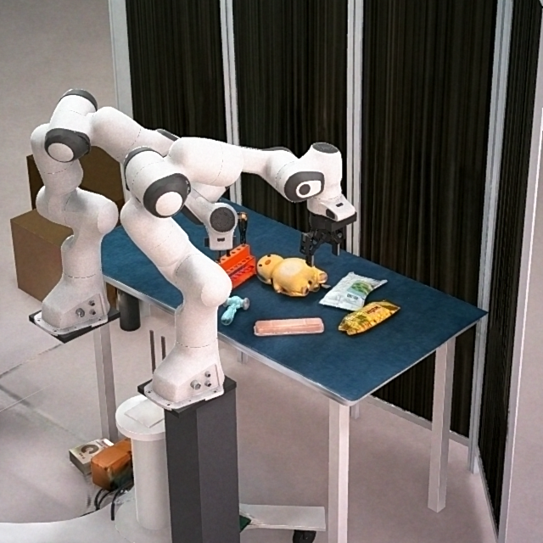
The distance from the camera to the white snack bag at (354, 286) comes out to 14.1 feet.
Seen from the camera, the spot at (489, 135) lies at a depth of 13.7 feet.
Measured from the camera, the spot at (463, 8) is 13.3 feet away.
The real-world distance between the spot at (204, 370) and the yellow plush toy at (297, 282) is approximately 1.8 feet.
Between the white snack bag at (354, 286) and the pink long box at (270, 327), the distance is 1.1 feet.
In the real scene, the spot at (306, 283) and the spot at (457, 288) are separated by 1.7 feet, point to point.
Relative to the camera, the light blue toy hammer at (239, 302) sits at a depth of 13.9 feet.
